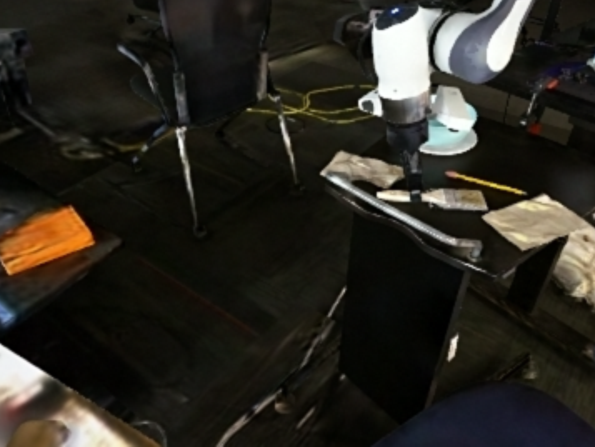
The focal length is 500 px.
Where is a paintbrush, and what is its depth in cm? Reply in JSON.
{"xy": [475, 197], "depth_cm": 97.5}
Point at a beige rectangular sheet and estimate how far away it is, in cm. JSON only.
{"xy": [520, 222], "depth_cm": 92.4}
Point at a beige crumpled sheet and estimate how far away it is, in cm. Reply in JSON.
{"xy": [350, 162], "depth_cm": 108.8}
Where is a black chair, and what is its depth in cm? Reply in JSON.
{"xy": [199, 95], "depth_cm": 184.4}
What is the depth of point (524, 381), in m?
1.457
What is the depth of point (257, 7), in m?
1.793
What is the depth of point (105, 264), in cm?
186.7
